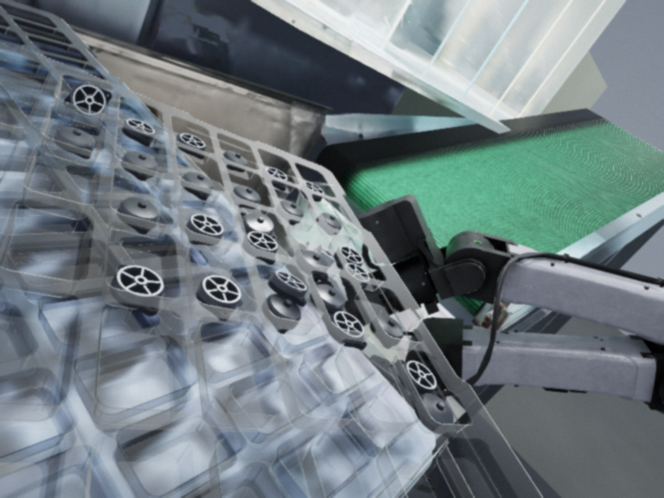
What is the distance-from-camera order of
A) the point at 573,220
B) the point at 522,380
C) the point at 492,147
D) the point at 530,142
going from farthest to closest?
the point at 530,142, the point at 492,147, the point at 573,220, the point at 522,380

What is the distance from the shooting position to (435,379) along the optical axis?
9.13 inches

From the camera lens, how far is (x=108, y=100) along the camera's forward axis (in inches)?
11.16

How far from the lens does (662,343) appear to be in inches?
18.70

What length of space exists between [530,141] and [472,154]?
287 mm

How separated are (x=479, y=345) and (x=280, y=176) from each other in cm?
32.5

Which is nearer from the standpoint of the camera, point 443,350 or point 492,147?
point 443,350

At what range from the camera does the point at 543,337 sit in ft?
1.774

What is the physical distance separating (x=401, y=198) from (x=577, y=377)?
0.278 metres

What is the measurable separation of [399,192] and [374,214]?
340mm

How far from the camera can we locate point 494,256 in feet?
1.604

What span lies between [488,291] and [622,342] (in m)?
0.164

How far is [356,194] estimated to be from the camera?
0.848 metres

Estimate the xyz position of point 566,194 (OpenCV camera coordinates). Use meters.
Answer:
(0.536, -0.125, 1.060)

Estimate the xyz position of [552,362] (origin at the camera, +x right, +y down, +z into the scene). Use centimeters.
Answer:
(24.5, 12.7, 51.8)

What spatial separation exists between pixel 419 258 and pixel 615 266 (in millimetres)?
1375

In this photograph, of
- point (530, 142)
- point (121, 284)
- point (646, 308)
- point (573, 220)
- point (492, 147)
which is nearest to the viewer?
point (121, 284)

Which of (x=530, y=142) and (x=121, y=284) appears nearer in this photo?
(x=121, y=284)

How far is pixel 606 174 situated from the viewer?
1235mm

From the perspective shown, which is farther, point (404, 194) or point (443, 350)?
point (404, 194)

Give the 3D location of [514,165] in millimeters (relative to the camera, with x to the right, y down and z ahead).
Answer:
(432, -197, 1097)

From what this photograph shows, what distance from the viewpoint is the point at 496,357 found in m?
0.531

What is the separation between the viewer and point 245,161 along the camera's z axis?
33.4 centimetres
